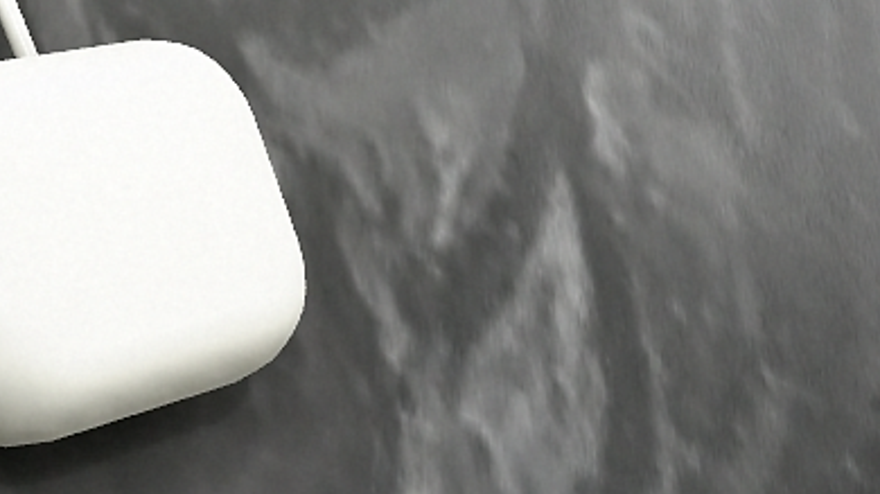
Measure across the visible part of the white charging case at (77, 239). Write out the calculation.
True size ≈ 4.3 cm
Edges: (20, 58), (134, 414)
Size in the image = √((134 − 20)² + (414 − 58)²) = 374 px
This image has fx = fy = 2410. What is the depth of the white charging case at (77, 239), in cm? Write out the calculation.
Distance from the camera = focal length × true size ÷ size in the image = 2410 × 4.3 ÷ 374 = 27.7 cm
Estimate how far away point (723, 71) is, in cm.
42.6
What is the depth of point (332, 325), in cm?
33.1
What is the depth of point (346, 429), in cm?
32.5
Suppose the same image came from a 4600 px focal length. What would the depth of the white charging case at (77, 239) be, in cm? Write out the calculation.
Distance from the camera = focal length × true size ÷ size in the image = 4600 × 4.3 ÷ 374 = 52.9 cm
